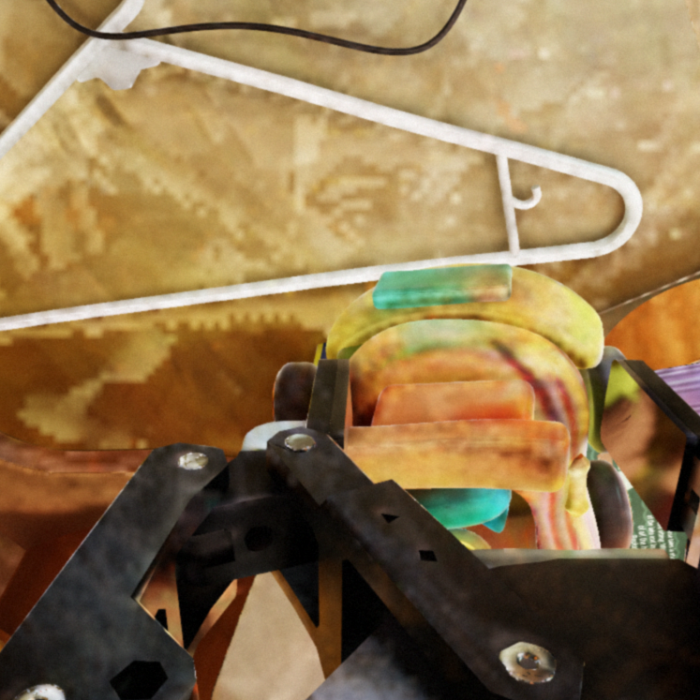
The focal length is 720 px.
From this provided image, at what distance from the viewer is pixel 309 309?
37.0 cm

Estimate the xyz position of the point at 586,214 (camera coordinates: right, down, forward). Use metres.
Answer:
(0.106, -0.061, 0.321)

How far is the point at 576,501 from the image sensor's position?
164 millimetres

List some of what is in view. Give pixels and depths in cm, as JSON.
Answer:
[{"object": "white hanger", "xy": [110, 56], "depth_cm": 29.3}, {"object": "thin black cable", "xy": [372, 49], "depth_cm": 25.6}]

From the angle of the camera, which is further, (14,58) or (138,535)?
(14,58)

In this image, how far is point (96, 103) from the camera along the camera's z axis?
31.2cm

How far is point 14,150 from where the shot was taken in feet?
1.084

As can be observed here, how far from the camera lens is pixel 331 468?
0.374 ft

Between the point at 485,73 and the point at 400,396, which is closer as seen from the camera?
the point at 400,396

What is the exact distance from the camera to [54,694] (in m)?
0.073

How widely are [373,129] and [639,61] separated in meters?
0.108

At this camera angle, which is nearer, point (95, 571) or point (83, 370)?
point (95, 571)

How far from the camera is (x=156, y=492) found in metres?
0.108

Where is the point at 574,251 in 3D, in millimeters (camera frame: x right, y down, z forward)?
(102, -45, 325)

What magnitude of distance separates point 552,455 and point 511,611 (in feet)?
0.197

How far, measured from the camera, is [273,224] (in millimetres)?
341

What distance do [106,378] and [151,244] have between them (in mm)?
102

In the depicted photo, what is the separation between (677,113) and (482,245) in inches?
3.80
